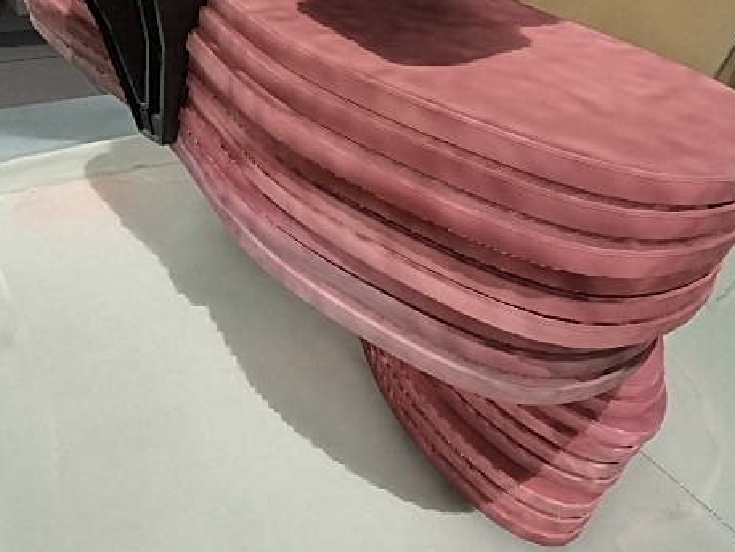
- Which lies at a shorter distance from the camera: the point at column 323, row 340 or the point at column 540, row 339? Reply in plain English.
- The point at column 540, row 339 is the nearer one.
- The point at column 556, row 130 or the point at column 442, row 475, which one's closer? Reply in plain English.
- The point at column 556, row 130, it seems.
- What's the camera's distance to the point at column 671, row 85, in cm? Reply in plain English.
- Looks like 13.9 cm.
- How far away does the point at column 219, row 308 sit from the point where this was shot, in cm? Reply in plain English.
- Depth: 27.1 cm.
- Give me the depth of the point at column 106, row 132. (Unit: cm) Reply in plain English.
- 35.9 cm, roughly.
- The point at column 323, row 340 and the point at column 442, row 475: distance, in cm? Reply in plain English.
- ~7.1 cm
